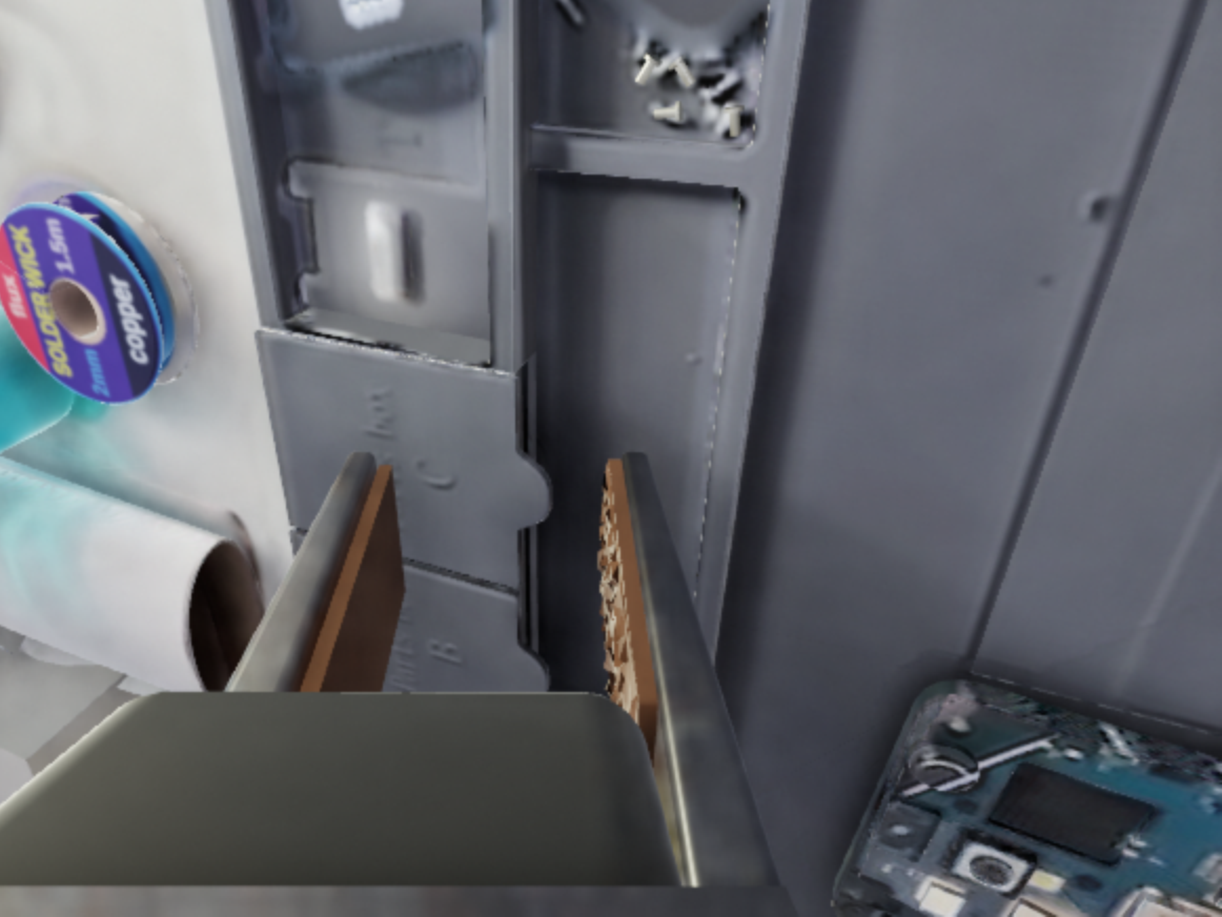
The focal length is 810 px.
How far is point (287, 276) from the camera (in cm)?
14.3
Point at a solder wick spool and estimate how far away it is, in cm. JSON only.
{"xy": [74, 316], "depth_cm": 16.7}
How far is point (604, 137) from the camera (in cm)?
11.2
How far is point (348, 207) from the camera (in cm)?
13.7
